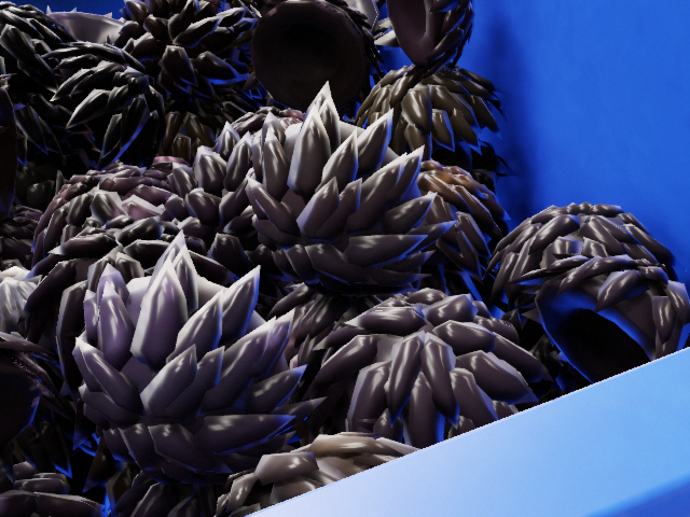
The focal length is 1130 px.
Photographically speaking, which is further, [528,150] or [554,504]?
[528,150]

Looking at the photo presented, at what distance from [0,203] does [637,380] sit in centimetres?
34.0

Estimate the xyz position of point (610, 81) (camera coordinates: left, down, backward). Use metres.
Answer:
(-0.093, -0.062, -0.395)

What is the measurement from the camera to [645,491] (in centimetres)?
15.3

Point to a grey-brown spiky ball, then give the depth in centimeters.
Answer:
[340,203], 31.3 centimeters

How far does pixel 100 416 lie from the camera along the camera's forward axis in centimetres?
27.4

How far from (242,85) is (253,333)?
340 millimetres

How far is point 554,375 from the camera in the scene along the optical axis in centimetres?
38.0

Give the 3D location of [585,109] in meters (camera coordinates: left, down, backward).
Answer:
(-0.089, -0.055, -0.420)

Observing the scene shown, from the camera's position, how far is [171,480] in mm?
287

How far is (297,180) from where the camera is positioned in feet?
1.042

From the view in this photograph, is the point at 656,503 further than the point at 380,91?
No

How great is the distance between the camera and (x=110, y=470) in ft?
1.202

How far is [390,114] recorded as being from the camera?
323 mm

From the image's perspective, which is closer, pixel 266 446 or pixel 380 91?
pixel 266 446

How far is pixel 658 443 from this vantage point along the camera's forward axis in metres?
0.159

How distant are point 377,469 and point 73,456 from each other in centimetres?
27.1

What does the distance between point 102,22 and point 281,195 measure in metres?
0.294
